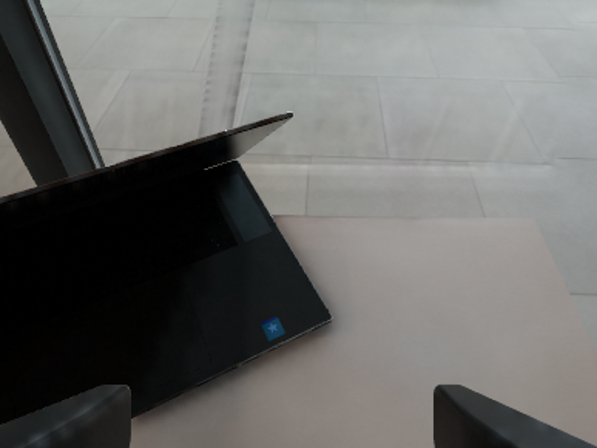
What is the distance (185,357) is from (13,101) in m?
0.34

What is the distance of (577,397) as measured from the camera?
0.40 meters

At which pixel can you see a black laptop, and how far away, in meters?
(99, 311), 0.438 meters

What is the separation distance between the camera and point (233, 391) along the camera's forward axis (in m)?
0.41

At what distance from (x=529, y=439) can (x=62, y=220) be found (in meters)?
0.54

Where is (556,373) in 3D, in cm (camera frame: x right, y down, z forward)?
(22.5, 12.7, 41.6)

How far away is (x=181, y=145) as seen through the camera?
31.4 cm

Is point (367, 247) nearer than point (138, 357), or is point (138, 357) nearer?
point (138, 357)

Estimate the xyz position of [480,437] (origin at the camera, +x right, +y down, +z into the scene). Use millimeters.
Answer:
(22, 26, 59)

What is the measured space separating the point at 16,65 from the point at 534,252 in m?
0.58

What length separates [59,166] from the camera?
0.57 m

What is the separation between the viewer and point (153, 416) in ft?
1.30

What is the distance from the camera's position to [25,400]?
38.9 cm

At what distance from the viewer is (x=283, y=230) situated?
1.708ft

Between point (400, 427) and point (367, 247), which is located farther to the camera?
point (367, 247)

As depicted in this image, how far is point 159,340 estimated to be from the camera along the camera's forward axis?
420mm

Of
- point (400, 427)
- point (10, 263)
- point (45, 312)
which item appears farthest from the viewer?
point (10, 263)

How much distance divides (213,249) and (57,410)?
1.383 feet
